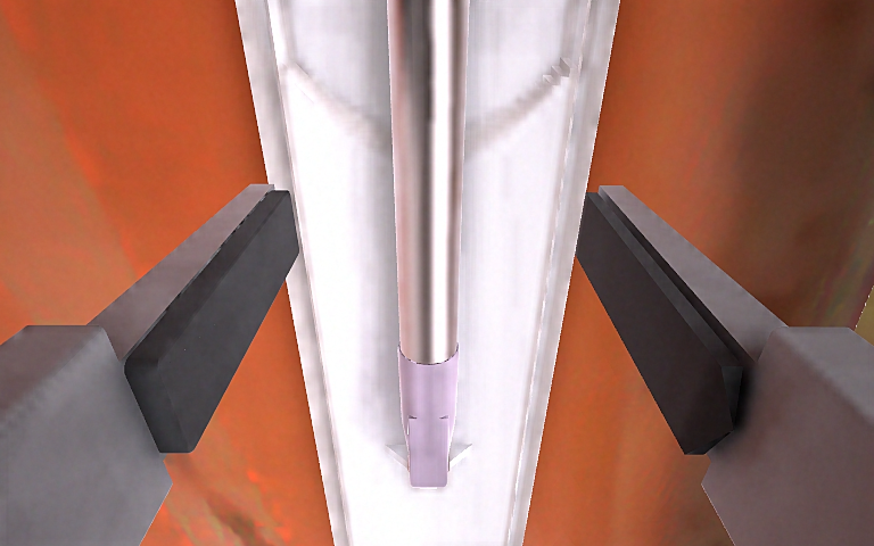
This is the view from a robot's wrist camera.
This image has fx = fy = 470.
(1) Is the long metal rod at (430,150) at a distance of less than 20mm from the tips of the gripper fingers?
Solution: Nope.
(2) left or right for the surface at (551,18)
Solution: It's right for the surface at (551,18).
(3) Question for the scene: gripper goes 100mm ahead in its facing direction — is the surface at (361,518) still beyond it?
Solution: Nope.
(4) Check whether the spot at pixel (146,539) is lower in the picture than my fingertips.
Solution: Yep.
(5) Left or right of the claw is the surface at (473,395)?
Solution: For the surface at (473,395), it's right.
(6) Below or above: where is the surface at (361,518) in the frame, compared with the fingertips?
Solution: In the frame, the surface at (361,518) is below the fingertips.
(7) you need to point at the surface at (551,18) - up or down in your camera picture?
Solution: Move up in the image.
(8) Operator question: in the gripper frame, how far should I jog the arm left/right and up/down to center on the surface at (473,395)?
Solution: Aligning the claw with the surface at (473,395) in the tool frame takes 17mm to the right and 121mm down.
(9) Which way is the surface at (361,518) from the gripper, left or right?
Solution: I'm going with left.
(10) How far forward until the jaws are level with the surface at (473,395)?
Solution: Approx. 77mm.
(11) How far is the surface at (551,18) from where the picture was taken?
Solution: 141mm from the camera.
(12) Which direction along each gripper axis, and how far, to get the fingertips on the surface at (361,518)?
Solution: You'd move 42mm to the left, 214mm down and 78mm forward.
